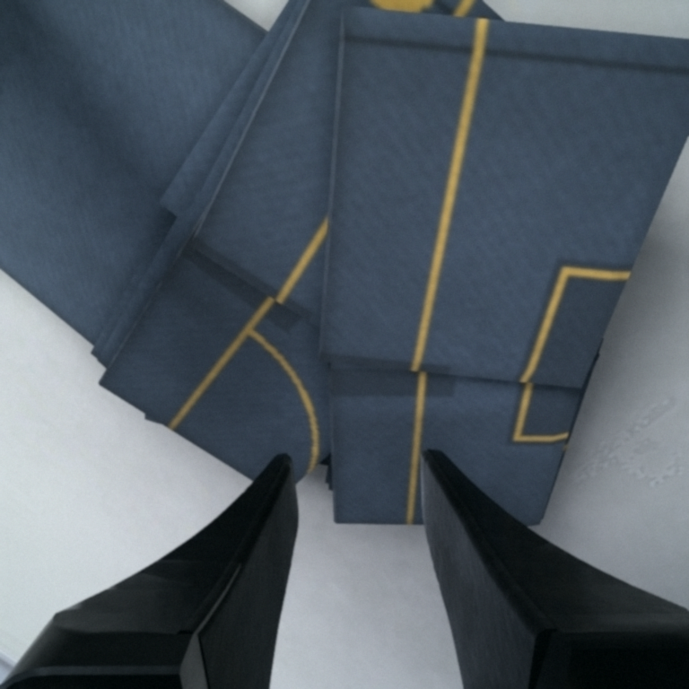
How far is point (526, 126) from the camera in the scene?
0.091 m

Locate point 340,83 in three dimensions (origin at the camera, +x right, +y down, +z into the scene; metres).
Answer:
(-0.001, -0.059, 0.089)

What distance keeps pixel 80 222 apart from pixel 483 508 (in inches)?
6.27

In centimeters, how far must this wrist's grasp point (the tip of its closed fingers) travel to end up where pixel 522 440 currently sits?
6.0

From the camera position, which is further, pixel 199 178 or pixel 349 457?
pixel 349 457

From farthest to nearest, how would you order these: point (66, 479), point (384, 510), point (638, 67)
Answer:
1. point (66, 479)
2. point (384, 510)
3. point (638, 67)

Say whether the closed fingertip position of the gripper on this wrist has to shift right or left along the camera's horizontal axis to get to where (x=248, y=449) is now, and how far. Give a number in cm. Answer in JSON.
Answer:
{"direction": "left", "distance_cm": 4.0}

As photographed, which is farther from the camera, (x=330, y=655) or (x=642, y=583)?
(x=330, y=655)

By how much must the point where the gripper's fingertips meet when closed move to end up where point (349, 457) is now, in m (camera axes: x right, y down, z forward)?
(-0.003, 0.001, 0.025)

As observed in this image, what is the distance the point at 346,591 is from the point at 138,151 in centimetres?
22.4

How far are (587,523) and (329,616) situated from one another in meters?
0.145

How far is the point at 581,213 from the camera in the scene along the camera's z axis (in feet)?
0.324

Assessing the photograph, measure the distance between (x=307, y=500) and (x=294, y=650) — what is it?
0.384 ft

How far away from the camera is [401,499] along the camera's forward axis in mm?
151

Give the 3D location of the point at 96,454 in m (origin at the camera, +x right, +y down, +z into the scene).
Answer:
(-0.124, 0.055, 0.199)

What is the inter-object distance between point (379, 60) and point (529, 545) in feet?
0.333

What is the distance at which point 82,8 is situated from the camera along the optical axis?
0.122 metres

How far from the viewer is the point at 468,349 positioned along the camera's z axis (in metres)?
0.117

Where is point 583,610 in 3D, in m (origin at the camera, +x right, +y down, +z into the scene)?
(0.030, 0.034, 0.050)

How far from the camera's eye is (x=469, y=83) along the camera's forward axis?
8.8 centimetres

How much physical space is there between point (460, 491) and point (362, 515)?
77 mm

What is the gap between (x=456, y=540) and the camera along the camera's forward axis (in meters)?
0.083

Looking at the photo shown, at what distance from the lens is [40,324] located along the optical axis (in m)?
0.174

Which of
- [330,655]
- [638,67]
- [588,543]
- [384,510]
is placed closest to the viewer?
[638,67]

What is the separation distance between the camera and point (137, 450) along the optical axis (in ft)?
0.639

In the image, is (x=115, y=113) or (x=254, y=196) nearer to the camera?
(x=254, y=196)

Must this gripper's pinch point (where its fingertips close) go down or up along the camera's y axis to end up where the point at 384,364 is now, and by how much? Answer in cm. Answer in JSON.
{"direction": "up", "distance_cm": 3.3}
